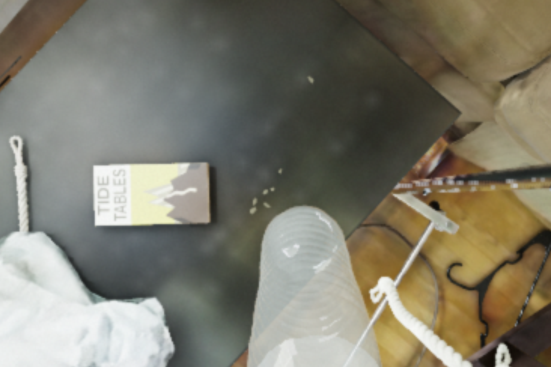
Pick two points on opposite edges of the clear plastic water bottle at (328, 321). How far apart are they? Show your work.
Actual size ≈ 5.6 cm
Edge pixels: (253, 323), (370, 321)
Size in pixels = √((370 − 253)² + (323 − 321)²) = 117 px
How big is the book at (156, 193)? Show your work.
Actual size ≈ 17.2 cm
Edge pixels: (95, 195), (209, 192)
Size in pixels = √((209 − 95)² + (195 − 192)²) = 114 px
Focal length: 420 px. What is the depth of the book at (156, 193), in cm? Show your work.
Distance = focal length × actual size / size in pixels = 420 × 17.2 / 114 = 63.4 cm
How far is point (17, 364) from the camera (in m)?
0.58
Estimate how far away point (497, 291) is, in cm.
111.7
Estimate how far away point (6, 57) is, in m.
1.10
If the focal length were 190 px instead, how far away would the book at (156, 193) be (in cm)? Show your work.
Distance = focal length × actual size / size in pixels = 190 × 17.2 / 114 = 28.7 cm
